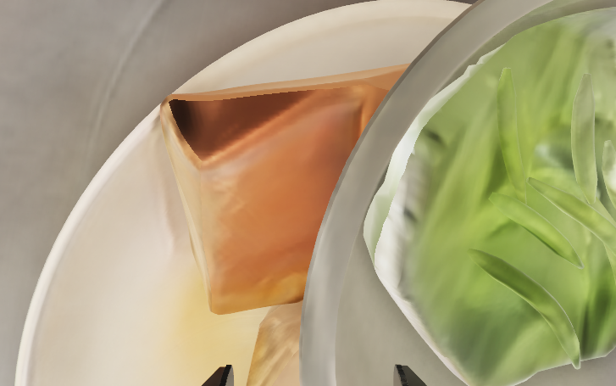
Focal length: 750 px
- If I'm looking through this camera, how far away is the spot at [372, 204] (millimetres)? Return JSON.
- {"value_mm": 214}
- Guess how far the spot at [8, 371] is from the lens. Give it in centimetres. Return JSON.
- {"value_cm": 28.2}
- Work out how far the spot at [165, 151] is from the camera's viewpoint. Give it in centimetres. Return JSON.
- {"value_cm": 23.8}
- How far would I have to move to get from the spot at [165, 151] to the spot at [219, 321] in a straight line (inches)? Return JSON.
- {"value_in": 3.6}
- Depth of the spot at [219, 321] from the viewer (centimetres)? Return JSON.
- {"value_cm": 30.2}
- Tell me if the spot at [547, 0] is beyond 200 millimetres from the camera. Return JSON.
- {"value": false}
